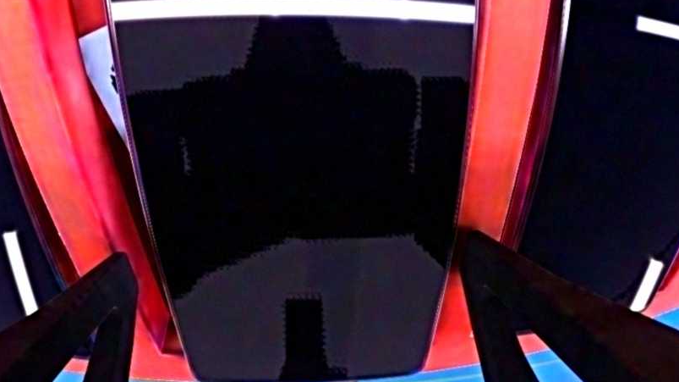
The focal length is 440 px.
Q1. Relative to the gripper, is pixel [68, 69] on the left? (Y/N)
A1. Y.

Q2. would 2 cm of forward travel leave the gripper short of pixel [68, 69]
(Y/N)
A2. N.

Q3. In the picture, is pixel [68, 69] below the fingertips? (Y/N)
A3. N.

